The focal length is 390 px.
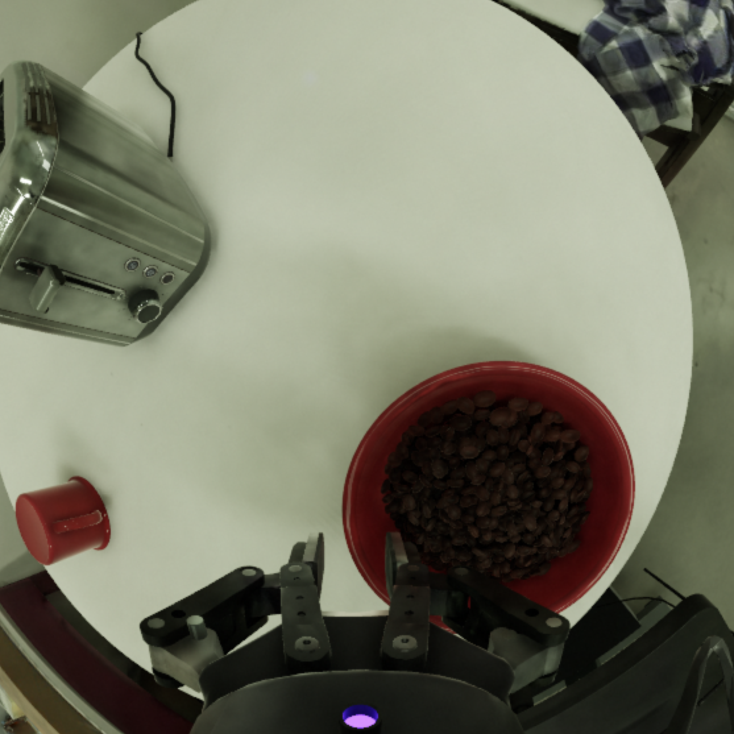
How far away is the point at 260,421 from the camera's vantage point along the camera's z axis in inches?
11.49

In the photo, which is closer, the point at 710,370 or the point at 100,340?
the point at 100,340

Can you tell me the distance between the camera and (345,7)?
0.901ft

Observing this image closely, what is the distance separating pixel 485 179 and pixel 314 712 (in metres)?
0.30

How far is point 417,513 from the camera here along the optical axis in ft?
0.73

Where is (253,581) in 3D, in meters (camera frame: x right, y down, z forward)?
(-0.041, 0.081, 0.126)

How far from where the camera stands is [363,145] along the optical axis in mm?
272

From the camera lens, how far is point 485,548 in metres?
0.22

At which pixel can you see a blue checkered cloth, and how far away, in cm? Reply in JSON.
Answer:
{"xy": [647, 33], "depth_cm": 31.7}

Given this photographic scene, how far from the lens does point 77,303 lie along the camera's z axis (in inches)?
8.60

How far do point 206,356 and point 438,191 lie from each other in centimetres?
22.6

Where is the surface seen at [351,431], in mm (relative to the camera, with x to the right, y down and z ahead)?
(-11, 46, 275)

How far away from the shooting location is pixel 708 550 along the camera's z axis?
0.79m

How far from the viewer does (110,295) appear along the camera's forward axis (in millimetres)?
236

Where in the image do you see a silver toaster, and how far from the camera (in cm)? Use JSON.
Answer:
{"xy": [75, 166], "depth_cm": 15.6}

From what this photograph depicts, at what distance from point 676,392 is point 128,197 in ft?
1.32

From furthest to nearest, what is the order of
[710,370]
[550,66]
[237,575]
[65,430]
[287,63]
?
[710,370] > [65,430] > [287,63] > [550,66] > [237,575]

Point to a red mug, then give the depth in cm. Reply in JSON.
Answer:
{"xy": [53, 513], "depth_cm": 27.7}

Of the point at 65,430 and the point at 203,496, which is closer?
the point at 203,496

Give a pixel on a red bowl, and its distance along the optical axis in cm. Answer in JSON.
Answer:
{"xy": [372, 531], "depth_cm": 22.0}

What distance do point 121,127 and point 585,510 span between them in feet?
1.49
